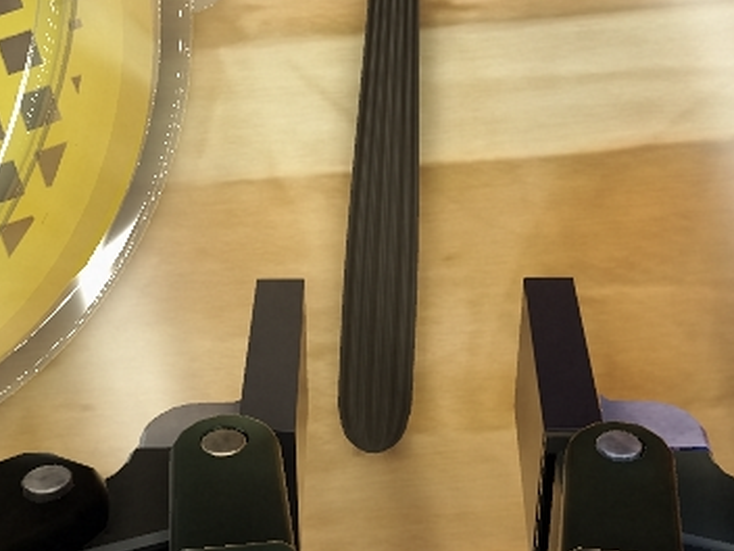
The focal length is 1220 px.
**Report the depth value at the black spoon located at <393, 149>. No need to be exact.**
23 centimeters.

**What is the depth value of the point at <242, 312>? No need to be exact.**
24 centimeters.

**checking depth order, the point at <190, 476> or the point at <666, 115> nearer the camera?**
The point at <190, 476>.

**Is the point at <438, 468> less than 10 centimeters away from where the picture was taken?**
No.

**Guess how far the point at <399, 499> is from the lens. No need to be exact.**
24 centimeters.

**how far apart the black spoon located at <393, 149> and the point at <242, 312>
No need to be exact.**
4 centimeters.

**Let me know the depth of the point at <461, 514>. No need to be exact.**
24 centimeters.

